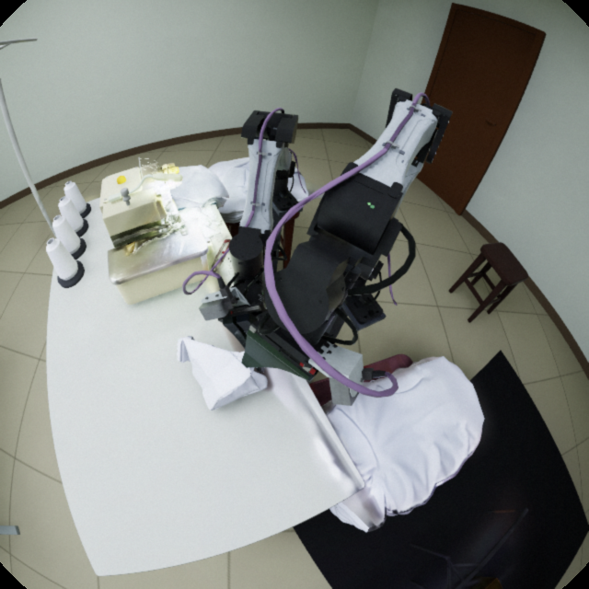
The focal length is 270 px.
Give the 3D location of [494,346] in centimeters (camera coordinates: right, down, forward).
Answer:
(135.5, 35.2, 149.2)

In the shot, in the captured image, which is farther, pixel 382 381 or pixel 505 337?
pixel 505 337

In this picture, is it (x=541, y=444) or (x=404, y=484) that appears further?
(x=541, y=444)

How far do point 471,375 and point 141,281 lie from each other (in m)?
1.69

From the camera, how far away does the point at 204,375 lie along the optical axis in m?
0.40

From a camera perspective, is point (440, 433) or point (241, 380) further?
point (440, 433)

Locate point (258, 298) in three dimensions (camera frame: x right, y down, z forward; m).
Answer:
(-0.065, 0.007, 0.487)

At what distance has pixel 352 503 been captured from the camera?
0.43m

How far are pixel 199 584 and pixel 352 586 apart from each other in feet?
2.10

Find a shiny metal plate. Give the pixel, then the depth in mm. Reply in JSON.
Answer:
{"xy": [171, 250], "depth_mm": 521}

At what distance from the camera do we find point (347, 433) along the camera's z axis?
0.52 meters

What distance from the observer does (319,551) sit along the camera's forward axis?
2.537 feet

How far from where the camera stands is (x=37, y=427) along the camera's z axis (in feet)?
2.75

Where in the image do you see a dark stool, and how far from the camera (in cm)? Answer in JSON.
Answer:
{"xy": [517, 273], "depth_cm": 128.1}

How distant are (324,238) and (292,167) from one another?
1.856 feet

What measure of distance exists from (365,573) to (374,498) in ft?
2.73

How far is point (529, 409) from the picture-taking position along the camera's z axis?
47.88 inches

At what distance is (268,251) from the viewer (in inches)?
8.38

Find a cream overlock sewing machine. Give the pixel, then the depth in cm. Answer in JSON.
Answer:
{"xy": [153, 205], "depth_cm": 46.6}

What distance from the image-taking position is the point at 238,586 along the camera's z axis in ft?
2.09

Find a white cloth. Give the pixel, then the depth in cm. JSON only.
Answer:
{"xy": [238, 382], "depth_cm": 38.2}
